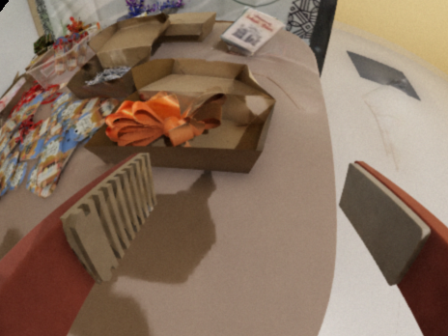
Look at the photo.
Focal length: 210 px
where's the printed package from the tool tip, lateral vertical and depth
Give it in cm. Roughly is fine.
3 centimeters right, 17 centimeters up and 39 centimeters forward
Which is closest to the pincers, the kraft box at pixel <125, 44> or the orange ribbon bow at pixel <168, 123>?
the orange ribbon bow
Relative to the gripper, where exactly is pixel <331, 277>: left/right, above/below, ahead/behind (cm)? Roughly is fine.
9 centimeters right, 14 centimeters down and 6 centimeters forward
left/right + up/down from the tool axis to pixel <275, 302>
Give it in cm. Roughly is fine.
3 centimeters right and 15 centimeters down
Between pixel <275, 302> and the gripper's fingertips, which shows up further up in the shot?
the gripper's fingertips
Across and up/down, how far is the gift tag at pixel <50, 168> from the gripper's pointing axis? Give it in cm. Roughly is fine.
30 centimeters left and 4 centimeters down
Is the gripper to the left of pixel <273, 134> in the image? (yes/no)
yes
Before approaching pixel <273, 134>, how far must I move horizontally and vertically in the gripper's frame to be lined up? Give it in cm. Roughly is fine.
4 centimeters right and 3 centimeters down
